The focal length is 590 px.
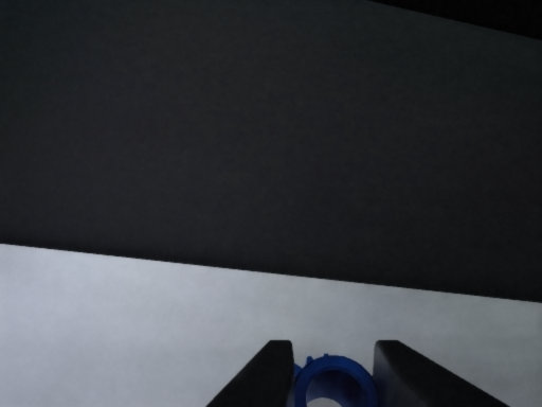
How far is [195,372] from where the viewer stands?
154mm

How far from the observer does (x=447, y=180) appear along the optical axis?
0.638 feet

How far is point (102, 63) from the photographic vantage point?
8.75 inches

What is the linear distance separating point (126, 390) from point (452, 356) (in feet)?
0.282

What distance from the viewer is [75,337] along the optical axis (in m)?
0.159

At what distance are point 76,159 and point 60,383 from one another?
78 mm

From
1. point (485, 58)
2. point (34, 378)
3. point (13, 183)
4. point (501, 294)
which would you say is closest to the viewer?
point (34, 378)

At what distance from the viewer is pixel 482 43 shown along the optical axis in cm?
22.8

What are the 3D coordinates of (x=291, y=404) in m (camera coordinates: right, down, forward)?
(0.003, 0.030, 0.087)

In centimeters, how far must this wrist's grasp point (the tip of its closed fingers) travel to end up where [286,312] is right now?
5.5

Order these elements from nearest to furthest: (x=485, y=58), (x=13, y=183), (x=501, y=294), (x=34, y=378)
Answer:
(x=34, y=378) → (x=501, y=294) → (x=13, y=183) → (x=485, y=58)

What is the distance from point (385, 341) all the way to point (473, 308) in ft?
0.230

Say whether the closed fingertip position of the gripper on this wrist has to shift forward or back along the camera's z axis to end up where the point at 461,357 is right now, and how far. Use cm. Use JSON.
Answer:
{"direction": "forward", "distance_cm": 4.8}

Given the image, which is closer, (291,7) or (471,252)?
(471,252)

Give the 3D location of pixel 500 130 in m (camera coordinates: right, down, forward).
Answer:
(0.080, -0.025, 0.206)

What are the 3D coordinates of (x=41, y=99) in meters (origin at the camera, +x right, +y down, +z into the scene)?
(-0.083, -0.038, 0.213)

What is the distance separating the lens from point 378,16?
23.6cm

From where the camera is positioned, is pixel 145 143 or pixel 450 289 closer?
pixel 450 289

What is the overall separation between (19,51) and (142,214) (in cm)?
9.1

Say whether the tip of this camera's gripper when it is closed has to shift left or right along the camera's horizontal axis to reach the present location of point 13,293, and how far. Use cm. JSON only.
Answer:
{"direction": "left", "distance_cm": 8.3}

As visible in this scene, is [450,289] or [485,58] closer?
[450,289]

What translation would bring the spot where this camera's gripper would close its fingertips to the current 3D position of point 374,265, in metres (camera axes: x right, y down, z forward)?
(0.021, -0.011, 0.070)

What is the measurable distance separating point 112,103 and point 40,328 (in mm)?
87

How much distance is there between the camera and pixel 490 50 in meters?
0.226

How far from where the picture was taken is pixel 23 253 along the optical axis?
0.172 metres

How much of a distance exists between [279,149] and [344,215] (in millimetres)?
33

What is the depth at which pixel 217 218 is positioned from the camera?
7.35 inches
